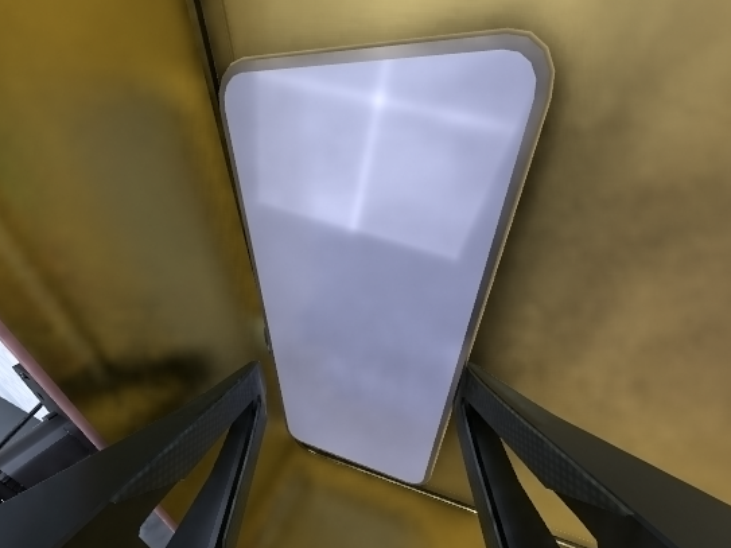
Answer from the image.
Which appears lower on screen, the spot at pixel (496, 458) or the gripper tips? The spot at pixel (496, 458)
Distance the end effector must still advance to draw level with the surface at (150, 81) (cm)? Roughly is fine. 1 cm
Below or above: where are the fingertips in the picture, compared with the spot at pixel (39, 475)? Above
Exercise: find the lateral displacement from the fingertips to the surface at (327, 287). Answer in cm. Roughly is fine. Left: 1 cm
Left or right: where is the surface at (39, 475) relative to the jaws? Left
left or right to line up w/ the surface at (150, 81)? Left
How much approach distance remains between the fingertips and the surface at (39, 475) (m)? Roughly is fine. 0.07 m
